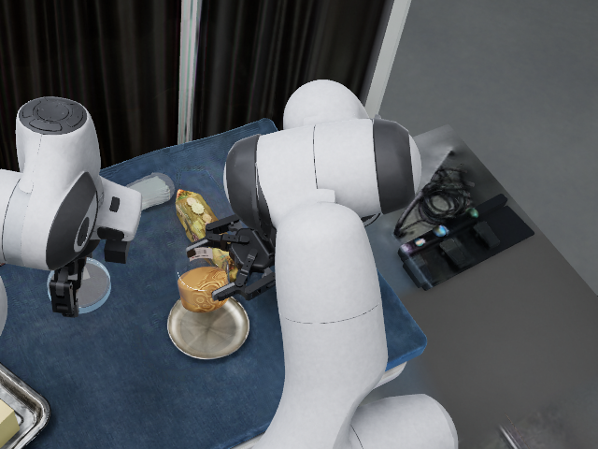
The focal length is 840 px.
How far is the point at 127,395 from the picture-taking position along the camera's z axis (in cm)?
133.0

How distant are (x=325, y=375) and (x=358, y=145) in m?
0.242

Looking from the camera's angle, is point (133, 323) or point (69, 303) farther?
point (133, 323)

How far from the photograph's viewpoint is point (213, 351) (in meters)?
1.394

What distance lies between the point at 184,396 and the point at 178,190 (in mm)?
393

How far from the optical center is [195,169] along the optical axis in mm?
1622

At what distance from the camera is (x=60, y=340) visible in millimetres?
1371

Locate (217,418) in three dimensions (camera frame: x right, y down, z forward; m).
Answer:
(-0.129, 0.306, 1.326)

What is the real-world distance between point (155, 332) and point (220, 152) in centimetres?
42.0

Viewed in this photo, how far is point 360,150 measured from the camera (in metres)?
0.885

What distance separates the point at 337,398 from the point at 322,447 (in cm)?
5.4

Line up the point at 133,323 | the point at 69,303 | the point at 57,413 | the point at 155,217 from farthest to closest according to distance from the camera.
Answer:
the point at 155,217 > the point at 133,323 > the point at 57,413 > the point at 69,303

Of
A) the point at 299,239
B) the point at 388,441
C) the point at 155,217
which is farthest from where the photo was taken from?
the point at 155,217

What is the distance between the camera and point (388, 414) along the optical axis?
0.934m

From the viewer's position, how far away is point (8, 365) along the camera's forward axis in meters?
1.334

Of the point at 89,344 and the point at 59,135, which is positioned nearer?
the point at 59,135

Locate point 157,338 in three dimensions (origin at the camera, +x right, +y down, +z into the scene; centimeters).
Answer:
(-23.6, 18.9, 139.6)

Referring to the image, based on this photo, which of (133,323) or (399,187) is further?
(133,323)

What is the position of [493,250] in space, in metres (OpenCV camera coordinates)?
(0.592, 0.078, 2.550)

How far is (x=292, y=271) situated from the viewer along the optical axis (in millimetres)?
844

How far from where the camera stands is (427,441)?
0.923 metres

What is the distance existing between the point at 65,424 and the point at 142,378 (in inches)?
5.36

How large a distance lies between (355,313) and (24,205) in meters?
0.349
